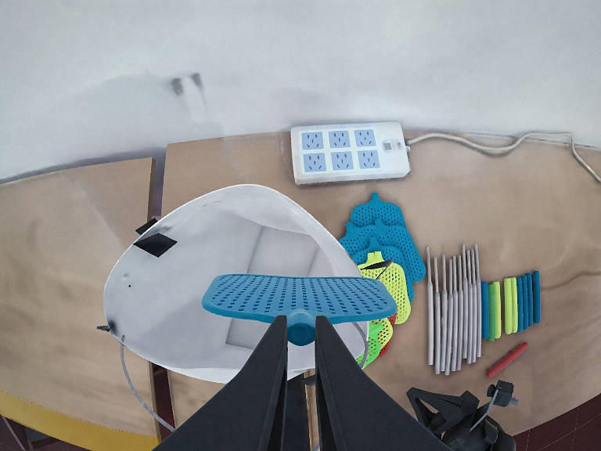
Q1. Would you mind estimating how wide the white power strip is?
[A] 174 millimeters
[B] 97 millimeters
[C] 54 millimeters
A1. [B]

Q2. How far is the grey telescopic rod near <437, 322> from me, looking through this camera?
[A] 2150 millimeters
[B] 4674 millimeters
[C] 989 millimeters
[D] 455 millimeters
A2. [D]

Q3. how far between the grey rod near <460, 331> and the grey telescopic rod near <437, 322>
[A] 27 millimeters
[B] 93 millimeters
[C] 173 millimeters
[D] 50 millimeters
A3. [D]

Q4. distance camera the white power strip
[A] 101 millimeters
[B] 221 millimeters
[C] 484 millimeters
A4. [C]

